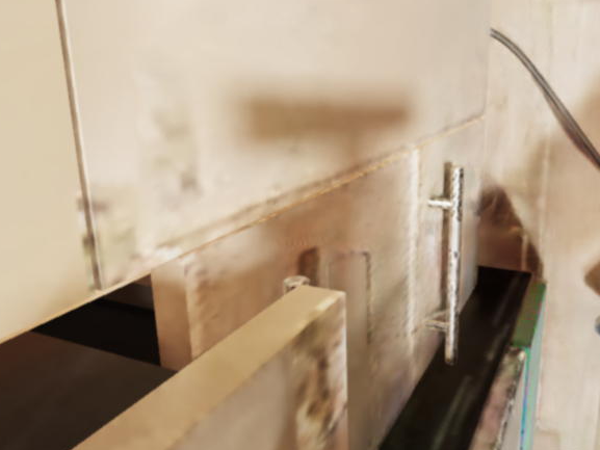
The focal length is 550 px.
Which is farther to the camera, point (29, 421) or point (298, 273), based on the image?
point (298, 273)

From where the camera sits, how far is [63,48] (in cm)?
16.6

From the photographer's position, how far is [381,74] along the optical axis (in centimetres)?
37.0

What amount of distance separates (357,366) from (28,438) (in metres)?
0.259

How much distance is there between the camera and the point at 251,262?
0.868 feet

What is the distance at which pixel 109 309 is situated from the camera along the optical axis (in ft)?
2.183

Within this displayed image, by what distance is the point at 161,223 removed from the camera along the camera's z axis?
20.6 cm

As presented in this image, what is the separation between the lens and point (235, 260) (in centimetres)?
25.4

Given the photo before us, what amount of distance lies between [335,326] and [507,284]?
0.678 meters

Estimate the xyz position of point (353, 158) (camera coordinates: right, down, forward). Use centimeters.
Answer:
(3.5, -4.2, 34.5)

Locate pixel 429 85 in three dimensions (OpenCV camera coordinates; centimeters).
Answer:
(11.7, -12.3, 47.1)

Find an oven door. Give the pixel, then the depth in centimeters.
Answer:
(507,384), 55.6 centimeters

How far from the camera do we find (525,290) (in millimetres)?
766

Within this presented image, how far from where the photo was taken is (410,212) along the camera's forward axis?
465 mm

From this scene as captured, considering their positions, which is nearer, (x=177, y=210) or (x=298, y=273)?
(x=177, y=210)

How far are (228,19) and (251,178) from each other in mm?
68

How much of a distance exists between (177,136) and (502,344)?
533mm

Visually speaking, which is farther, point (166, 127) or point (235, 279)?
point (235, 279)
